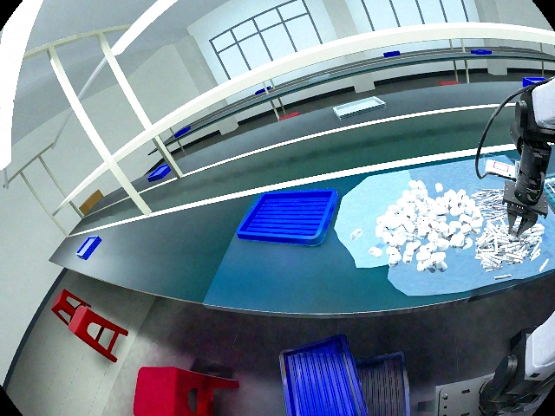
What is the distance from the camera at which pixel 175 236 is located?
3.013 feet

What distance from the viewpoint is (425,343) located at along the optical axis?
779 millimetres

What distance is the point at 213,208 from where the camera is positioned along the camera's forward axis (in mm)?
967

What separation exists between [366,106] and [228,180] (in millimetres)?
938

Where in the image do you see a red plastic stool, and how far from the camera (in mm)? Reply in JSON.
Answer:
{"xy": [163, 395], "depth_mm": 609}

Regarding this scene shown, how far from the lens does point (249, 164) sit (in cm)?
121.4

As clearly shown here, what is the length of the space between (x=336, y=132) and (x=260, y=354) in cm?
128.1

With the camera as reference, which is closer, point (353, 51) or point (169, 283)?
point (353, 51)

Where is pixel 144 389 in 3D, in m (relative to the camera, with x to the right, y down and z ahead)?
(-0.584, 0.797, 0.643)

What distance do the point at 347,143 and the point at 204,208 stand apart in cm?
71.7

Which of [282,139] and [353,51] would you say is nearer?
[353,51]

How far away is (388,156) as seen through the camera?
76.0 centimetres

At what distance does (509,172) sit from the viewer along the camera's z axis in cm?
42.0

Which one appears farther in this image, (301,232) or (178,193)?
(178,193)

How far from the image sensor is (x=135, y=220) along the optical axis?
4.331 feet

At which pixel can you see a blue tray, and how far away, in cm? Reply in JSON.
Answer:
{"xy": [264, 223], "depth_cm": 73.5}

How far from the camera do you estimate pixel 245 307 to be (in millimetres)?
508

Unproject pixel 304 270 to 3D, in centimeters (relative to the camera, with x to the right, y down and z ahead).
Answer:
(6.6, 15.1, 52.9)

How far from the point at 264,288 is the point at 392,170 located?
1.791 feet
